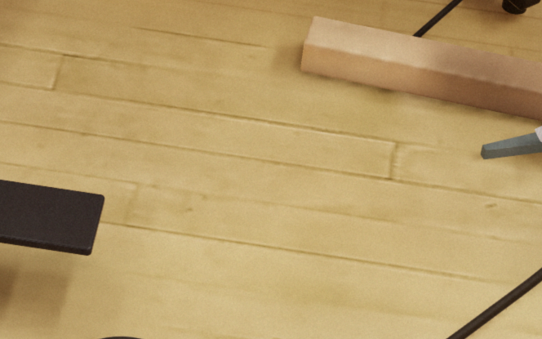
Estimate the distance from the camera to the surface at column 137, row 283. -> 5.3 feet
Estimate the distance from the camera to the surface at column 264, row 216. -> 5.6 feet
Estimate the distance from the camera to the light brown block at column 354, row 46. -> 6.1 feet
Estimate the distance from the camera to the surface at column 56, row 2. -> 6.3 feet
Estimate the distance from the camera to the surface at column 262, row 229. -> 5.5 feet
